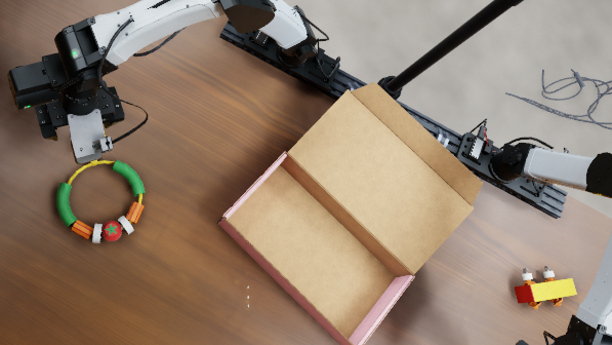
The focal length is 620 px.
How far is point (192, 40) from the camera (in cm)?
128.1
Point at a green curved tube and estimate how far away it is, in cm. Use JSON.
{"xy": [66, 214], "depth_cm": 108.9}
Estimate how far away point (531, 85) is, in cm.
237.7
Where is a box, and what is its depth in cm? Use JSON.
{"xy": [345, 242], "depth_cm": 120.2}
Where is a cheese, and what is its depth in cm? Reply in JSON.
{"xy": [524, 292], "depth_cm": 122.0}
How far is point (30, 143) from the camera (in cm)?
113.8
